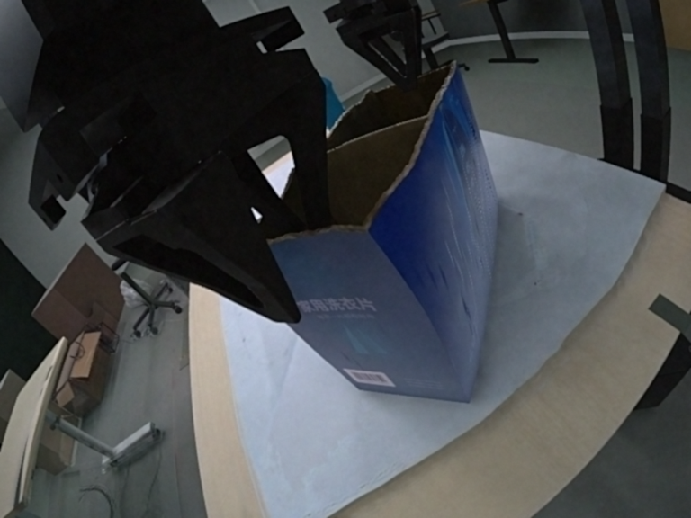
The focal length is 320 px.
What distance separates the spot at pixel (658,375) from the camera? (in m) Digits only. 0.375
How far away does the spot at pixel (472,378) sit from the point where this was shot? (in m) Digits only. 0.205
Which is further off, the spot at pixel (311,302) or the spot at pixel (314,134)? spot at pixel (311,302)
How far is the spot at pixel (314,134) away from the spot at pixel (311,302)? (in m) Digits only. 0.087
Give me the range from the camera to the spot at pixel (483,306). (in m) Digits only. 0.234
